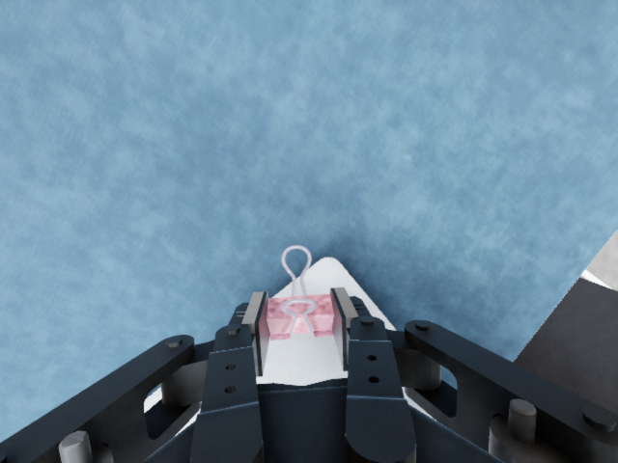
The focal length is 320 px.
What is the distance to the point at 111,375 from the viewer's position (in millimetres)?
88

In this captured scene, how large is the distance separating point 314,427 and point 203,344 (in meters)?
0.059

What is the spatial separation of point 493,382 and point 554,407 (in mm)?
12

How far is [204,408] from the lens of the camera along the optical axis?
2.61 inches

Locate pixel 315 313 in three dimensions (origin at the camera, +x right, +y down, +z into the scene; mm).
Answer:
(3, 37, 145)

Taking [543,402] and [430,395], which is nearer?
[543,402]

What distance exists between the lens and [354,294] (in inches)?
8.90

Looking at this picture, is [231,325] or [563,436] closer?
[563,436]

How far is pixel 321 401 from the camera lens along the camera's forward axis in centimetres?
7.5

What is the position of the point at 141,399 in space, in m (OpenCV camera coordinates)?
(-0.045, 0.045, 0.085)

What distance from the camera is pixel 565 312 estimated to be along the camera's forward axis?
39.5 cm

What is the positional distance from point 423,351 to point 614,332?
0.382 m

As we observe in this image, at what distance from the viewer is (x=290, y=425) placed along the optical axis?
0.068 m

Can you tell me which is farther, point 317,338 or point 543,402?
point 317,338

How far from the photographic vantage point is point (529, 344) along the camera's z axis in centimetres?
40.8

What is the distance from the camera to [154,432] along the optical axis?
9.2 centimetres
